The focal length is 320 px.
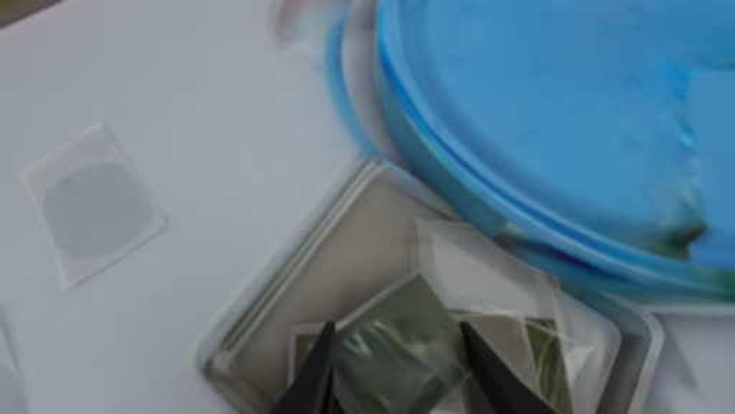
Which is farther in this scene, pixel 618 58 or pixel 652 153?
pixel 618 58

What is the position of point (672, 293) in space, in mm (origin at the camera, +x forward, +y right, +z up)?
(132, 126, -36)

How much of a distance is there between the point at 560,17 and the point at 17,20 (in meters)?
0.411

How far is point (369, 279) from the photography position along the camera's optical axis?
0.168 meters

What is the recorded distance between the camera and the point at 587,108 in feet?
0.574

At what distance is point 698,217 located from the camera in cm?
14.8

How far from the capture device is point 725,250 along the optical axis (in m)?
0.150

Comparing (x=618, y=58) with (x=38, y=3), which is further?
(x=38, y=3)

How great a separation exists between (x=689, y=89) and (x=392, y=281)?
0.200 m

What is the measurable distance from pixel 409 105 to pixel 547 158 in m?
0.075

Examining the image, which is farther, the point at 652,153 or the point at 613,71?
the point at 613,71

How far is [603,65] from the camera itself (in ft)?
0.617

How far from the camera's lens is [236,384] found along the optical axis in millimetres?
146

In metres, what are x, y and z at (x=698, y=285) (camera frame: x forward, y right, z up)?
(0.128, 0.133, -0.032)

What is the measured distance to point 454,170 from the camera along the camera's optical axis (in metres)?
0.153

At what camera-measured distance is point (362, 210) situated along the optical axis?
0.602ft

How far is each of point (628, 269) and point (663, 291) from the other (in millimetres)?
18

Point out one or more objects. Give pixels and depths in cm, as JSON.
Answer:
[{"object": "clear flat packet", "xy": [101, 200], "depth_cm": 19.1}]
